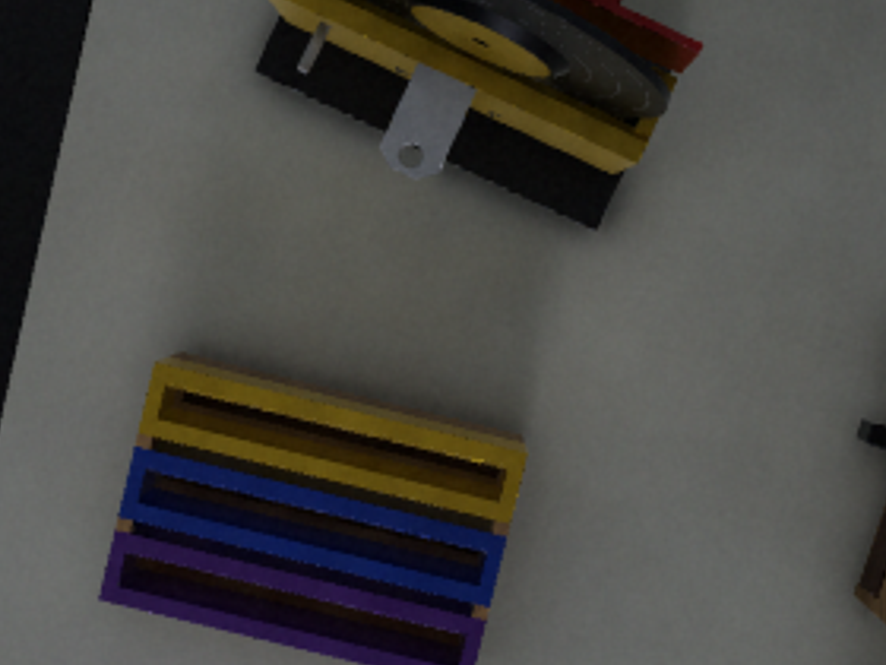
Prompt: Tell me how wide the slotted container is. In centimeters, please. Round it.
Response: 11 centimeters

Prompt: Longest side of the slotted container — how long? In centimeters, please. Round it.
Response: 17 centimeters

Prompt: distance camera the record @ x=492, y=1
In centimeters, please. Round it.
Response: 54 centimeters

